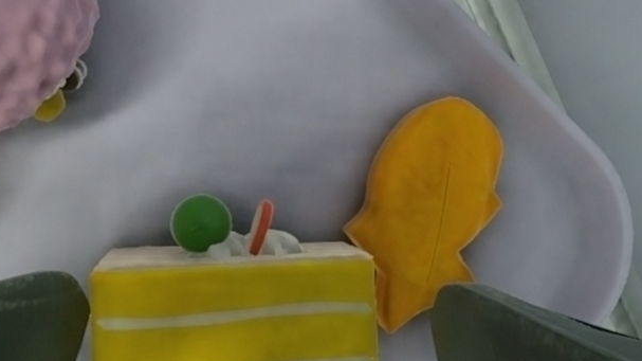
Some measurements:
Query: pointing line of jaws within 2 cm of the surface at [86, 138]
Result: no
Query: What distance along the pointing axis separates the jaws from the orange fish at [424, 162]? Answer in cm. Just the number.
Result: 2.7
Query: Determine if the end effector, advanced 2 cm along its pointing direction, would still be short of the surface at [92, 100].
Result: yes
